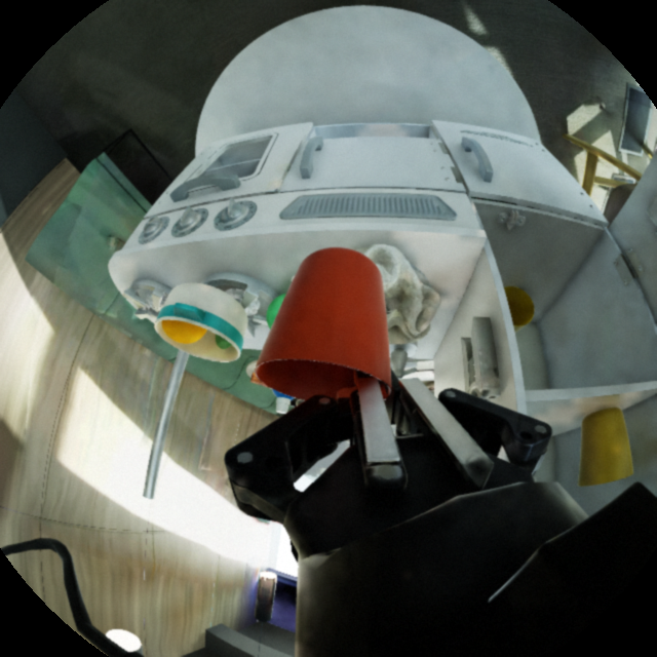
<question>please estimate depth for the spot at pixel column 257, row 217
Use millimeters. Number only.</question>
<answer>295</answer>
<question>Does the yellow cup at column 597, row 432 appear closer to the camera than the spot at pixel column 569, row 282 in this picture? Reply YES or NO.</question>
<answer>YES</answer>
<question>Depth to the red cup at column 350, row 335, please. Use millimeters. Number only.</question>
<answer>124</answer>
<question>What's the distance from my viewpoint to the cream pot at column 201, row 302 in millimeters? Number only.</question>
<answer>294</answer>
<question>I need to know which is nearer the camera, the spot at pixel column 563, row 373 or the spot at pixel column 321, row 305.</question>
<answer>spot at pixel column 321, row 305</answer>
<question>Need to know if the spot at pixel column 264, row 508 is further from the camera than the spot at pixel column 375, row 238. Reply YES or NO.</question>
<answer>NO</answer>
